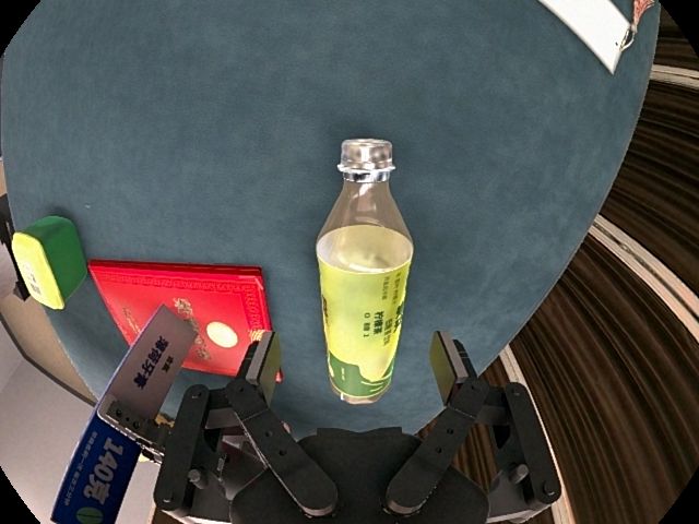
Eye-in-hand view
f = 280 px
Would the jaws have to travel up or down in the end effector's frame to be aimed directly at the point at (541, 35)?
up
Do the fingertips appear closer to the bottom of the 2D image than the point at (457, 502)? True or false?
false
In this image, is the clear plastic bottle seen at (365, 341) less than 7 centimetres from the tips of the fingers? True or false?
true
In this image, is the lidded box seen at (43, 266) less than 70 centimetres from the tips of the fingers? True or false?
true
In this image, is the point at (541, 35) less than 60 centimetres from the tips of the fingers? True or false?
true
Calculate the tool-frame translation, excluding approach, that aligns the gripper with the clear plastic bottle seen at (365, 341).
right 0.7 centimetres; down 2.1 centimetres
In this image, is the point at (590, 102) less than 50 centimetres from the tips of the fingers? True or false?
true
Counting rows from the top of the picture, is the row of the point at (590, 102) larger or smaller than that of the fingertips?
smaller
